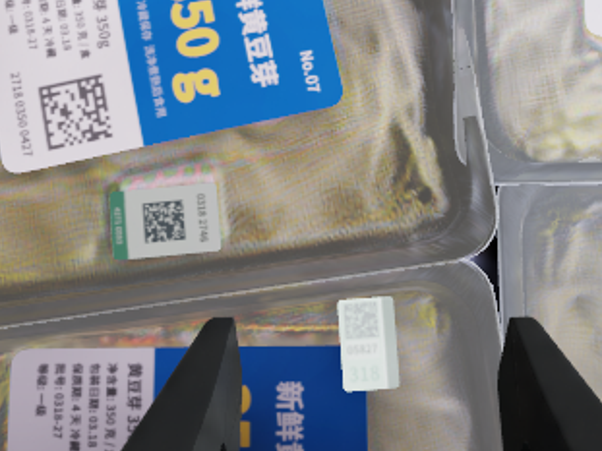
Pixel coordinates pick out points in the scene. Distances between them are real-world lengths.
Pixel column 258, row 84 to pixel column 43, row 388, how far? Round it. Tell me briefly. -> That's roughly 11 cm.
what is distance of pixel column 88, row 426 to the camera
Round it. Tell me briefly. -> 23 cm.
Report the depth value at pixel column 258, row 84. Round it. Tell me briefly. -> I'd estimate 23 cm.
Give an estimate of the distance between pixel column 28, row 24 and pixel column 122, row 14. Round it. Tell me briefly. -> Around 3 cm.
